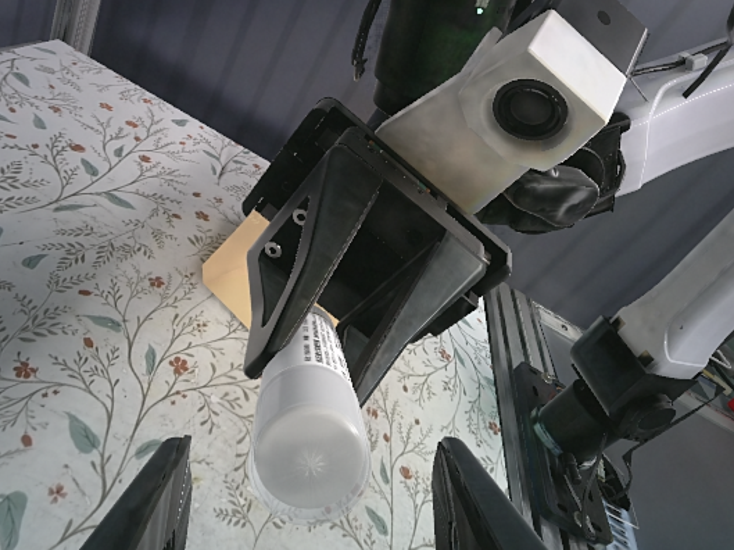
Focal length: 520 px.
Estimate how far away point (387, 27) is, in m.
0.245
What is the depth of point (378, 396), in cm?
48.4
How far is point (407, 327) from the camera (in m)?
0.163
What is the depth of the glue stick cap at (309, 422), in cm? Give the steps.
Real size ≈ 3.4 cm
Endpoints: (309, 363), (309, 526)
Size in pixels = 526 - 363 = 163 px
Distance from the camera = focal length × real size / size in pixels = 520 × 3.4 / 163 = 10.8 cm
